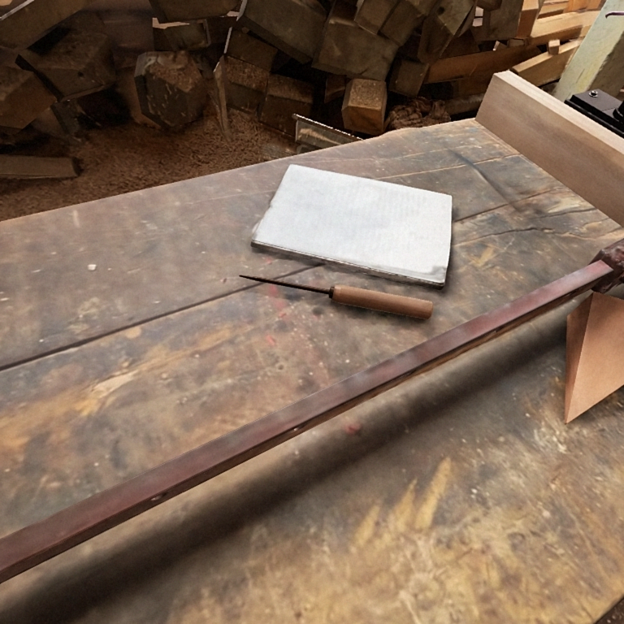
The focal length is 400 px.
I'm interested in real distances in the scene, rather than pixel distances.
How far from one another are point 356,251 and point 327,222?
0.060m

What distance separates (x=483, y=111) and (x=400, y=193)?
0.164m

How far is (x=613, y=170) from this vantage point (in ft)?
1.423

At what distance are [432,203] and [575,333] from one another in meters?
0.236

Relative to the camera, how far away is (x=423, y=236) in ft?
1.623

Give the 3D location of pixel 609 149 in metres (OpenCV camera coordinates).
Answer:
(0.324, -0.176, 0.430)

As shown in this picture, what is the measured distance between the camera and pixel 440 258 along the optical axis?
0.474 m

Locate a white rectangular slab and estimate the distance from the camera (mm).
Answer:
(333, 231), 492 mm

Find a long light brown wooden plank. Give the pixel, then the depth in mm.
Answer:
(547, 120), 477 mm

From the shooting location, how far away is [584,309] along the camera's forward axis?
42.7 centimetres

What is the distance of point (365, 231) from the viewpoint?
0.495 meters

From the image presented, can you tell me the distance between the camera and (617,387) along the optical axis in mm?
380

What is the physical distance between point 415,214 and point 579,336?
23.6cm

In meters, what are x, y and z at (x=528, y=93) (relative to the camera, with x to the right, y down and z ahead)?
(0.268, -0.271, 0.489)

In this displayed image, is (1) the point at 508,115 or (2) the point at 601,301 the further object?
(1) the point at 508,115

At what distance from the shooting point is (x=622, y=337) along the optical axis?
15.85 inches

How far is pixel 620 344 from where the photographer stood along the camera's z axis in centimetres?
39.9

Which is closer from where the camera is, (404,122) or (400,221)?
(400,221)

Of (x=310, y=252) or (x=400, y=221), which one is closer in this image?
(x=310, y=252)
